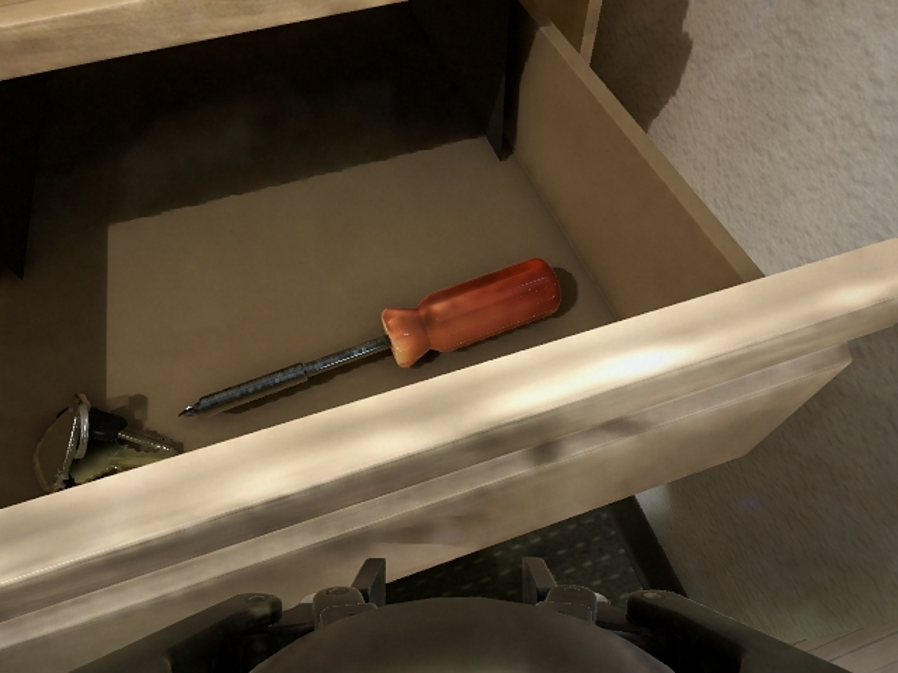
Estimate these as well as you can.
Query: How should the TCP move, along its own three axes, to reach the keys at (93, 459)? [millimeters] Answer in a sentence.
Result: Move 163 millimeters to the left, 37 millimeters up and 66 millimeters forward.
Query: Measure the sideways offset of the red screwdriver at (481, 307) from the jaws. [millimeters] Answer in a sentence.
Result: The lateral shift required before the jaws line up with the red screwdriver at (481, 307) is 14 millimeters to the right.
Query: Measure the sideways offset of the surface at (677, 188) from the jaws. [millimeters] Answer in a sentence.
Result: The lateral shift required before the jaws line up with the surface at (677, 188) is 87 millimeters to the right.
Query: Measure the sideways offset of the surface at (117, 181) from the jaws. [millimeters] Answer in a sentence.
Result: The lateral shift required before the jaws line up with the surface at (117, 181) is 219 millimeters to the left.
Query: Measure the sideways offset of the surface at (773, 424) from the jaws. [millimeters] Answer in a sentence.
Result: The lateral shift required before the jaws line up with the surface at (773, 424) is 139 millimeters to the right.
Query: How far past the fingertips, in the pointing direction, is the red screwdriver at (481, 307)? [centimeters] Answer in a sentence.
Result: Ignoring sideways offset, the red screwdriver at (481, 307) is ahead of the fingertips along the approach axis by 6.9 centimeters.
